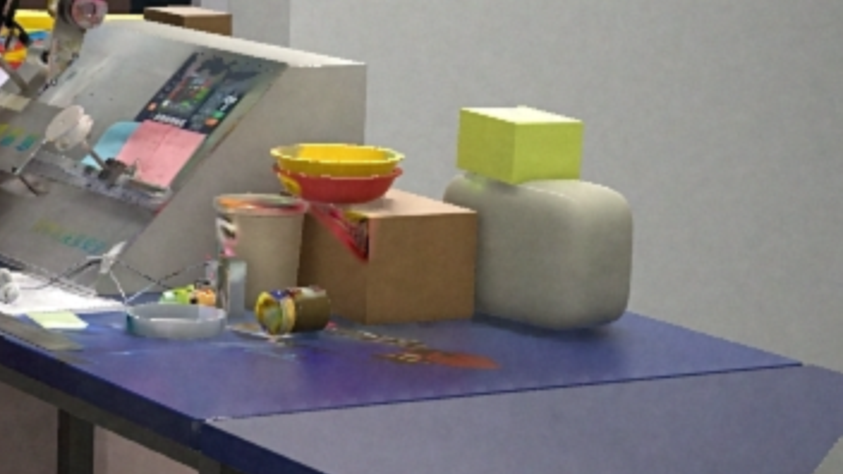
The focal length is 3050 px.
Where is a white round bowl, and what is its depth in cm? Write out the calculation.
Location: (149, 321)
Opposite edges: (124, 320), (227, 320)
Apparent span = 227 - 124 = 103 px
Actual span ~ 10.3 cm
Depth = focal length * actual span / apparent span = 3050 * 10.3 / 103 = 305.0 cm
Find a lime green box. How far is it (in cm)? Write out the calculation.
Location: (501, 142)
Opposite edges: (457, 141), (581, 150)
Apparent span = sqrt((581 - 457)**2 + (150 - 141)**2) = 124 px
Actual span ~ 13.5 cm
Depth = focal length * actual span / apparent span = 3050 * 13.5 / 124 = 332.1 cm
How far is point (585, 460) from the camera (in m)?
2.580
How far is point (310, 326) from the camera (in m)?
3.075
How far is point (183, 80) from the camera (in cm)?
345.6
